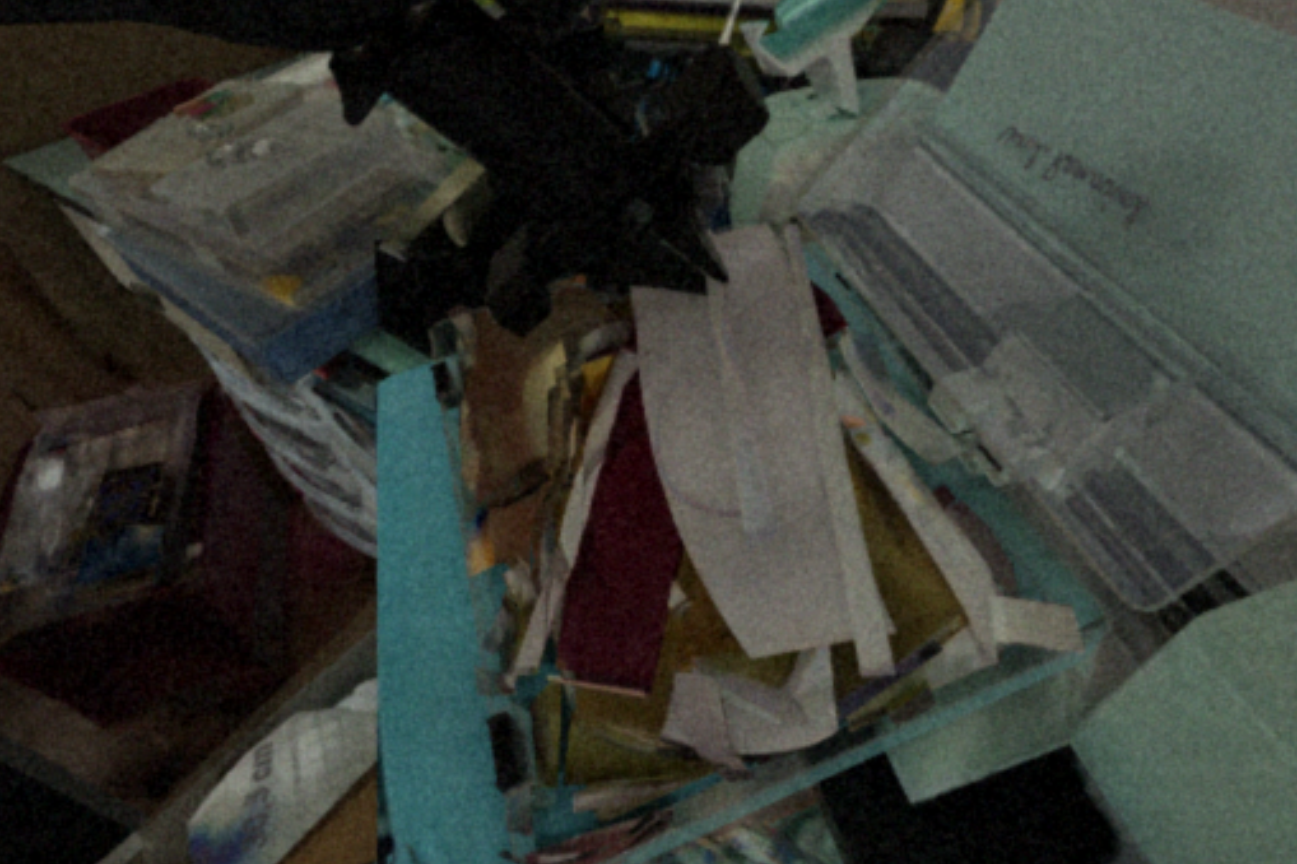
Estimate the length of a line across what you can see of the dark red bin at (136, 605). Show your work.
Physical span ≈ 45.7 cm
Opposite edges: (68, 436), (148, 733)
Apparent span = √((148 - 68)² + (733 - 436)²) = 308 px
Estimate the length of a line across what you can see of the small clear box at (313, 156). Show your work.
Physical span ≈ 18.3 cm
Opposite edges: (178, 229), (394, 114)
Apparent span = √((394 - 178)² + (229 - 114)²) = 245 px
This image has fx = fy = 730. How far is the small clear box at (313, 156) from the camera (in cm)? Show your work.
Distance = focal length × physical span / apparent span = 730 × 18.3 / 245 = 54.5 cm
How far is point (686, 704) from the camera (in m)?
0.306
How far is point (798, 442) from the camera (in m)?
0.381
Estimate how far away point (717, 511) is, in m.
0.358
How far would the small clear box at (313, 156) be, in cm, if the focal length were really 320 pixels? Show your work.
Distance = focal length × physical span / apparent span = 320 × 18.3 / 245 = 23.9 cm
